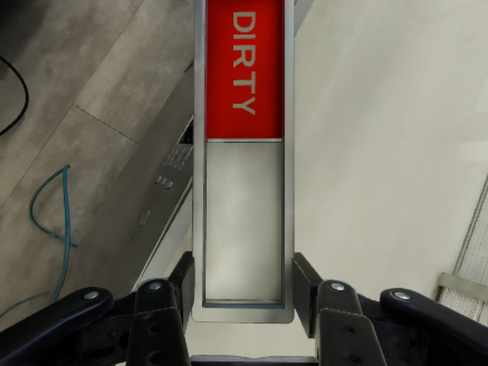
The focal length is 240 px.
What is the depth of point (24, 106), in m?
0.770
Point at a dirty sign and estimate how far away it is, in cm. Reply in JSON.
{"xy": [244, 39], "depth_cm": 12.7}
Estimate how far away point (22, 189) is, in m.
0.797
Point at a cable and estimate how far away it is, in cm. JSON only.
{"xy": [57, 289], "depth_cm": 39.1}
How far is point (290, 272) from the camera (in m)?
0.117
